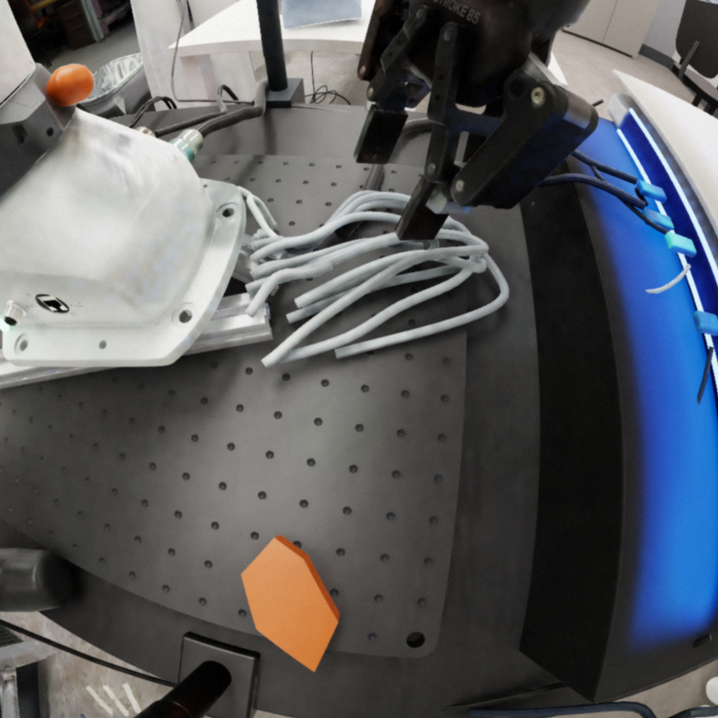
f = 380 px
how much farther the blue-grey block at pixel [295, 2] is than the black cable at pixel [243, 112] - 18.0 centimetres
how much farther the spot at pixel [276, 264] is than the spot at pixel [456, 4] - 13.5 centimetres
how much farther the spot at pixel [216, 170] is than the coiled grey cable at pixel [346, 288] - 6.4 centimetres
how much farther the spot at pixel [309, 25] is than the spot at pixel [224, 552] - 31.1 centimetres
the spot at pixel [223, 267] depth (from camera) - 21.0 centimetres
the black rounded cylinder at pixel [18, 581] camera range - 14.6 centimetres
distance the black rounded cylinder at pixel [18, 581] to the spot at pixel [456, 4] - 38.9 centimetres
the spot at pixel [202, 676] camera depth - 14.8 centimetres
